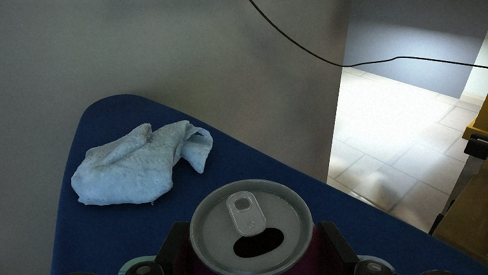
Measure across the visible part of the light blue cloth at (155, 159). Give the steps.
True span: about 15.4 cm
Endpoints: (79, 196), (210, 134)
Span in the image = sqrt((210 - 79)^2 + (196 - 134)^2) = 145 px
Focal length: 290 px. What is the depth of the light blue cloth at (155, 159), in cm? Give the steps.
Distance from the camera = focal length * true span / span in the image = 290 * 15.4 / 145 = 30.8 cm
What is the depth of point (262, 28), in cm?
67.6
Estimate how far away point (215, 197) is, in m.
0.143
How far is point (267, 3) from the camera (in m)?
0.657
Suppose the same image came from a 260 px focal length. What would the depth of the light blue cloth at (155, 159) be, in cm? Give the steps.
Distance from the camera = focal length * true span / span in the image = 260 * 15.4 / 145 = 27.6 cm
